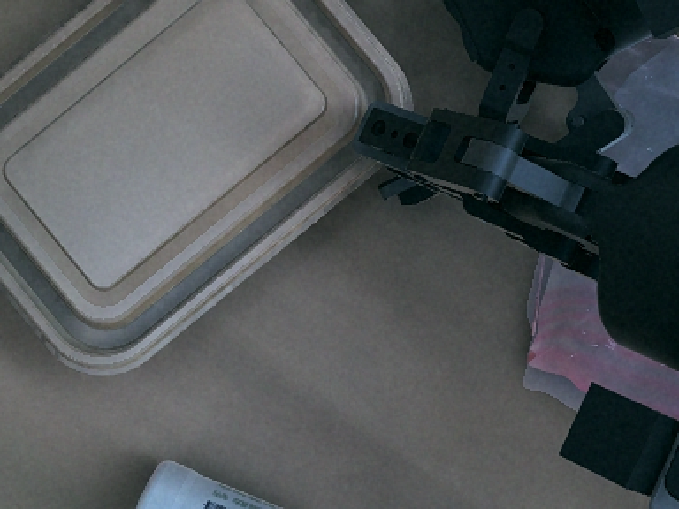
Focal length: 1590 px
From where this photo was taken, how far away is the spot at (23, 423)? 68.3cm.
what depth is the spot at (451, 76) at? 68.1cm.
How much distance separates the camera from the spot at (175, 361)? 68.1cm.
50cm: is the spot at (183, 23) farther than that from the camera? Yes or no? Yes.
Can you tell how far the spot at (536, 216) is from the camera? 53.2cm.
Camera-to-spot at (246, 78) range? 62.4cm.
